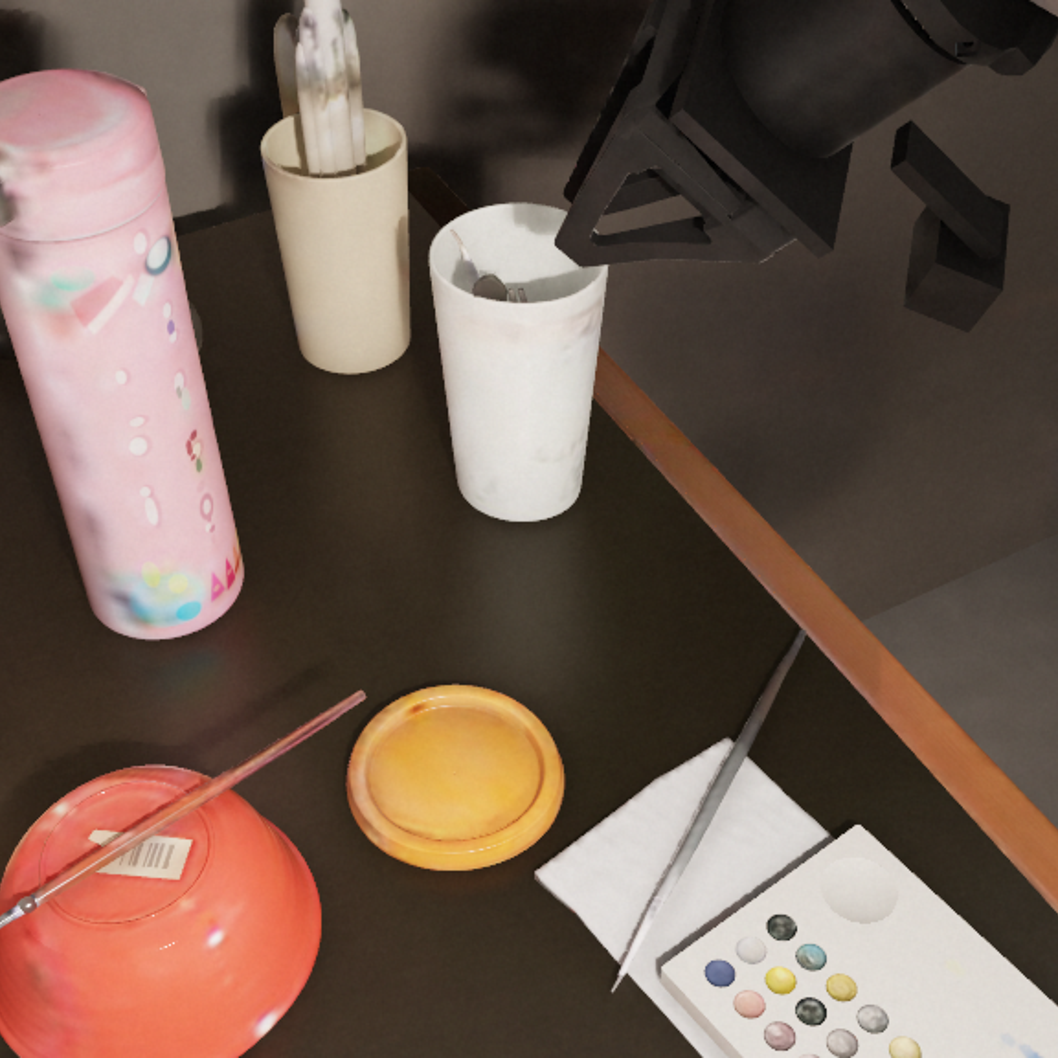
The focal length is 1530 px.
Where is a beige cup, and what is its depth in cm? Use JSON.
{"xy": [360, 210], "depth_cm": 68.3}
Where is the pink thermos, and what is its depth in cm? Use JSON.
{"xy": [147, 419], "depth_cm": 55.2}
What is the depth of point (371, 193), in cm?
68.0
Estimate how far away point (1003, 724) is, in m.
1.576
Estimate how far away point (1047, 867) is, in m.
0.546
